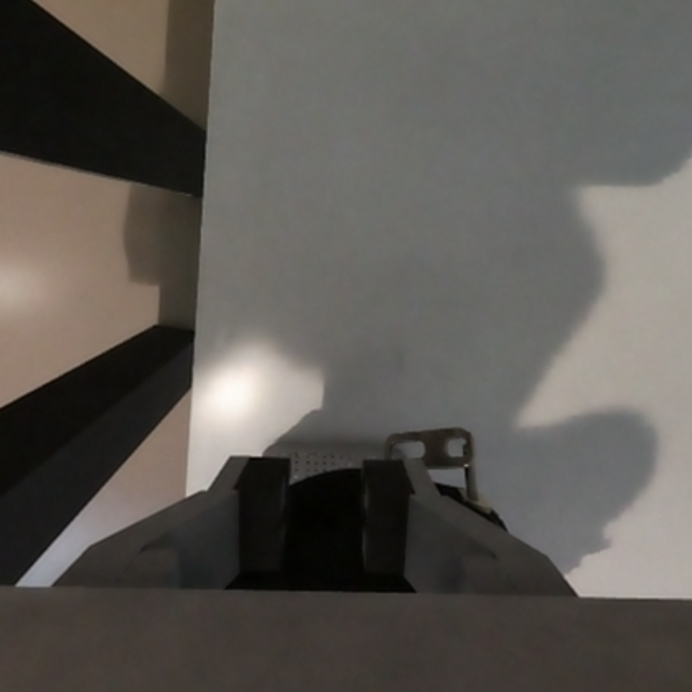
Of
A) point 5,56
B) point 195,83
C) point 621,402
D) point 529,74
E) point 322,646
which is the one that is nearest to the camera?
point 322,646

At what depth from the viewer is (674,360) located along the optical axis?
210mm

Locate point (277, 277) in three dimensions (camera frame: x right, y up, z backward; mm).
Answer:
(-38, 38, -185)

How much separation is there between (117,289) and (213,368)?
927 mm

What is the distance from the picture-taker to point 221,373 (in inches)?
7.95

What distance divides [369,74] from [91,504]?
1.494 metres

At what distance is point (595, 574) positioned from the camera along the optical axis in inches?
10.56

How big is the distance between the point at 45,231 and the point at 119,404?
2.064ft

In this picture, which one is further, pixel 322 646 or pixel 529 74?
pixel 529 74

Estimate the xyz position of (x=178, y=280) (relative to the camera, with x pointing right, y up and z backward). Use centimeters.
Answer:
(-46.4, 18.2, -92.2)

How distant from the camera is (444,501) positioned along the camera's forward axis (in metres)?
0.067

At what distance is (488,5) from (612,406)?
0.747 ft

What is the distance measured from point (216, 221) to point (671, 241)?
9.62 inches

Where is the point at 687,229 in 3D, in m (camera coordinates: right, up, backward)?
(0.183, 0.063, -0.184)

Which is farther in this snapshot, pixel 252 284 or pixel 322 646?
pixel 252 284

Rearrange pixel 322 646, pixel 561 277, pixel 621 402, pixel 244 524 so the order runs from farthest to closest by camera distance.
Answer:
pixel 621 402
pixel 561 277
pixel 244 524
pixel 322 646

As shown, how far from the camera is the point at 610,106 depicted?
16.3 centimetres

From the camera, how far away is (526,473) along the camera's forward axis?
234mm

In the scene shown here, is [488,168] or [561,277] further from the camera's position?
[561,277]

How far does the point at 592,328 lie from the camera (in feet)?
0.661

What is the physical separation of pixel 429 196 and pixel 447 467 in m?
0.138

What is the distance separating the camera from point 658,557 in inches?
10.42

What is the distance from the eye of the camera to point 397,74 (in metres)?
0.155
